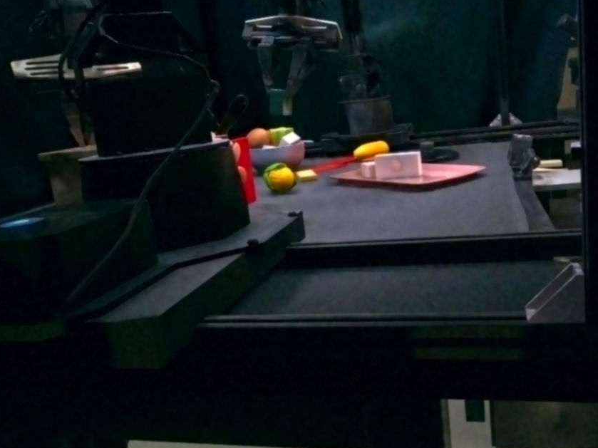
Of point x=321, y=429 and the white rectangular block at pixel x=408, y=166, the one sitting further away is the white rectangular block at pixel x=408, y=166.
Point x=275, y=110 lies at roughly 86.8 cm from the camera.
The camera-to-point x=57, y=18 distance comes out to 70.3 cm.
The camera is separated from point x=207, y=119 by 49.3 cm.
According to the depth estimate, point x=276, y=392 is 35.4 cm from the camera.
